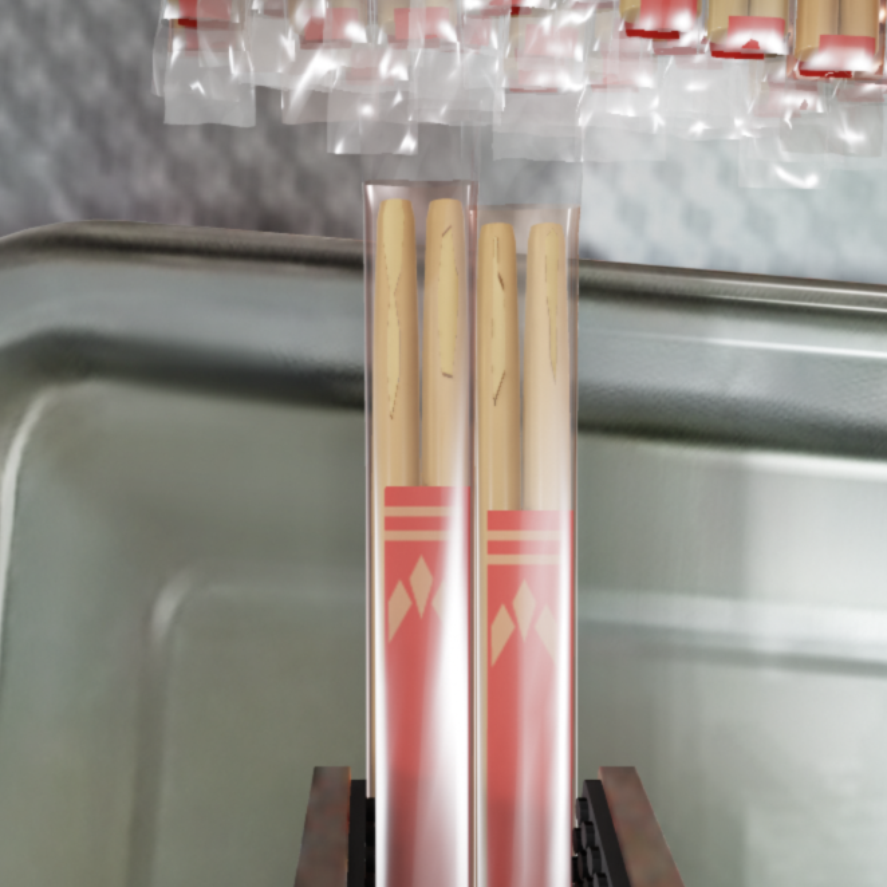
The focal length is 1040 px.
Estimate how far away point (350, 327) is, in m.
0.166
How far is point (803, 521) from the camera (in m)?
0.174
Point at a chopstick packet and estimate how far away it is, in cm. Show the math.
Location: (416, 264)
Edges: (365, 543), (471, 543)
Apparent size = 471 - 365 = 106 px
Physical size ≈ 1.3 cm
Depth = focal length * physical size / apparent size = 1040 * 1.3 / 106 = 12.8 cm
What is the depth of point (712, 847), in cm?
17.4
